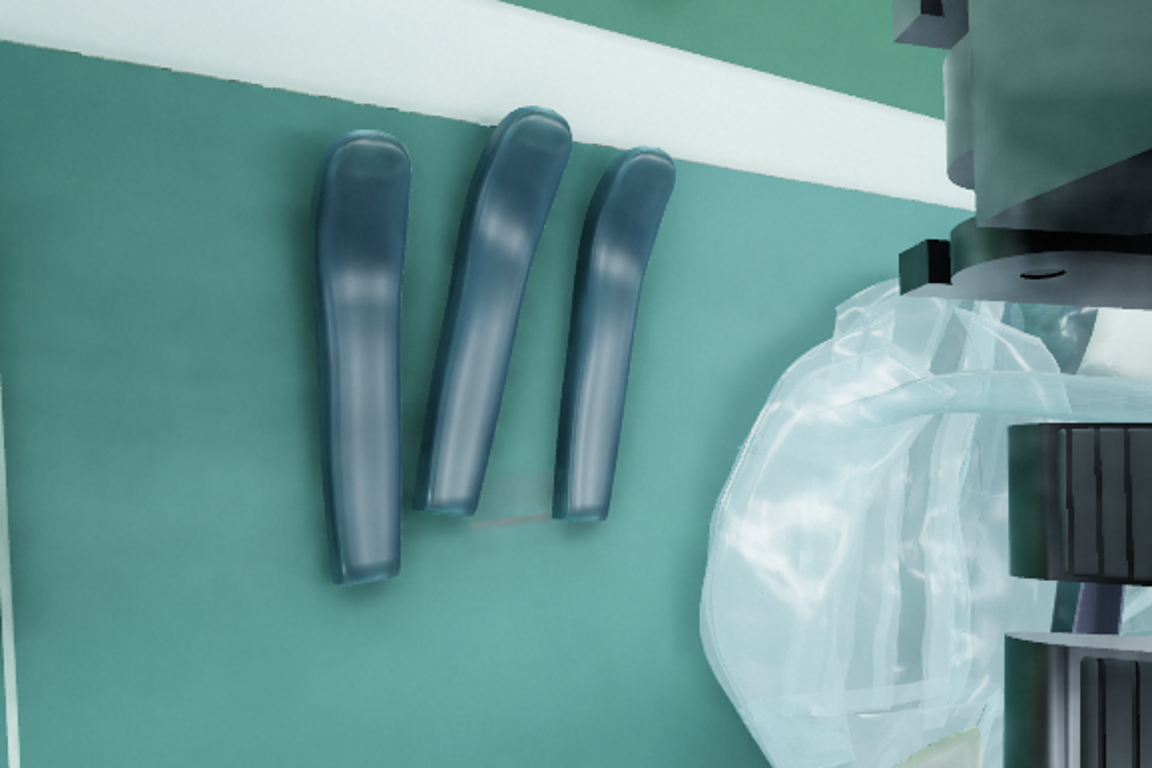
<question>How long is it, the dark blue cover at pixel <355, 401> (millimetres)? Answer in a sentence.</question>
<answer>The longest side of the dark blue cover at pixel <355, 401> is approximately 127 mm.</answer>
